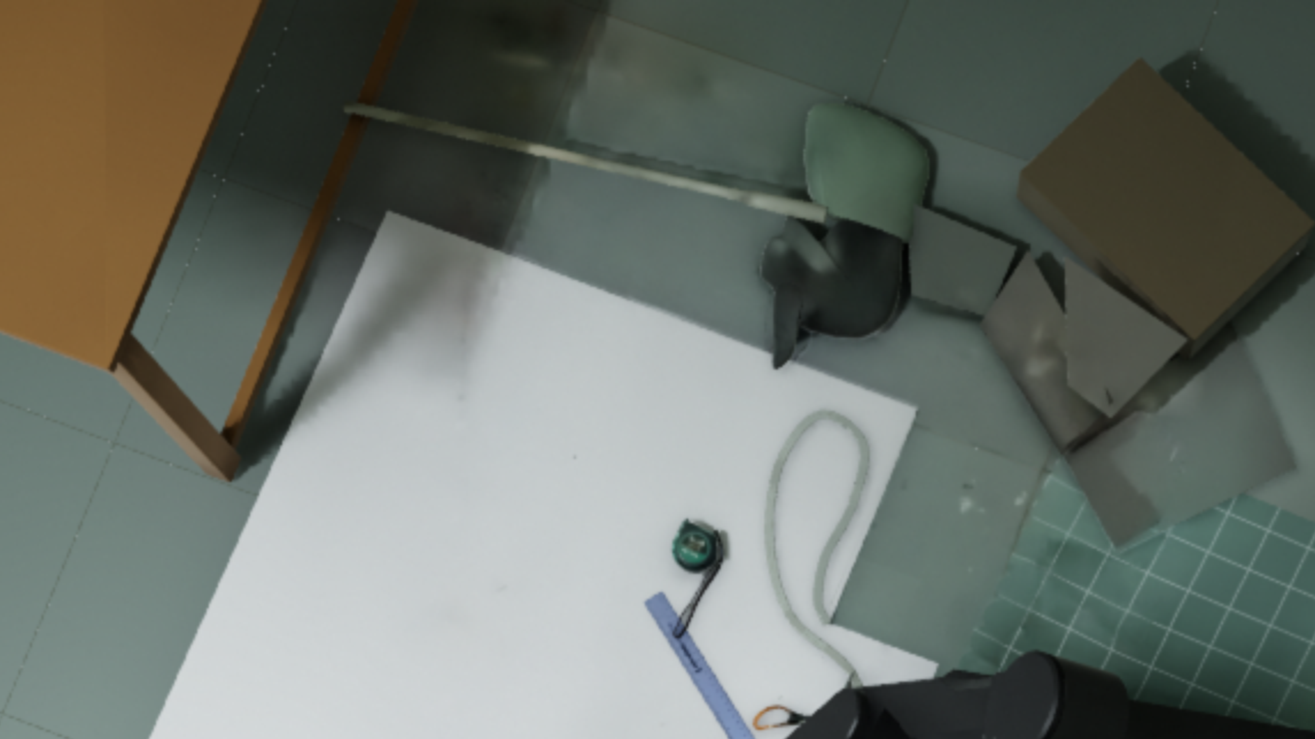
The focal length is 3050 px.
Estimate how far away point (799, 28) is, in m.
4.26
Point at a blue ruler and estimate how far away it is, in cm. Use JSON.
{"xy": [728, 714], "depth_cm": 412.0}
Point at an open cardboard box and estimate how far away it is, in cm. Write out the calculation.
Location: (1109, 187)
Endpoints: (1034, 158), (1283, 472)
Size in pixels = √((1283 - 1034)² + (472 - 158)²) = 401 px
Physical size ≈ 54.0 cm
Distance from the camera = focal length × physical size / size in pixels = 3050 × 54.0 / 401 = 410.7 cm
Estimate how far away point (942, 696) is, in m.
3.56
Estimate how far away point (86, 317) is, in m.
3.47
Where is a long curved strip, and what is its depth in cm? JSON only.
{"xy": [776, 581], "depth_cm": 413.8}
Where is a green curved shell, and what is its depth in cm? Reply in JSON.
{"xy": [838, 157], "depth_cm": 415.4}
